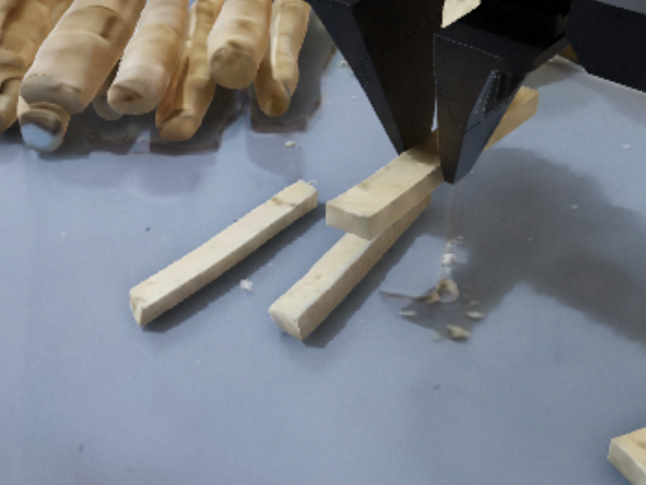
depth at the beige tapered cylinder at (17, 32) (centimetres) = 43
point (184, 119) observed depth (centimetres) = 39
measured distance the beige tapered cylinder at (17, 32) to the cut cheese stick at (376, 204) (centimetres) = 24
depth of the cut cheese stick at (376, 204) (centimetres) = 29
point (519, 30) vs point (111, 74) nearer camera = point (519, 30)
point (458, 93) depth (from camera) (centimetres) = 27
